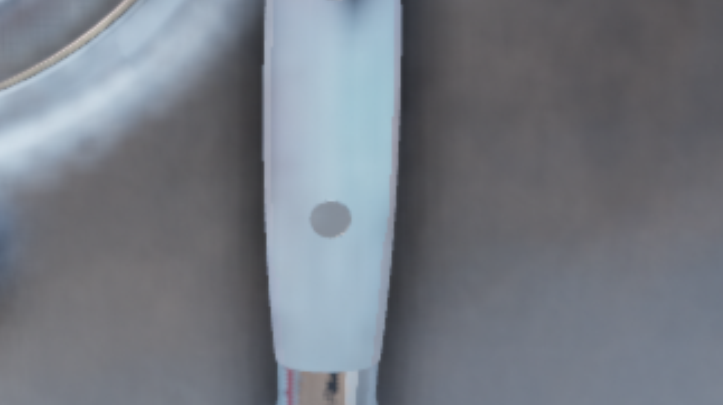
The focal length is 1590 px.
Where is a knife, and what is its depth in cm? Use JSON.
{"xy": [316, 90], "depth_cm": 19.5}
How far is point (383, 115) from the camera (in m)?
0.197
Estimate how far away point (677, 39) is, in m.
0.202
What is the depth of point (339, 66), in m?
0.194
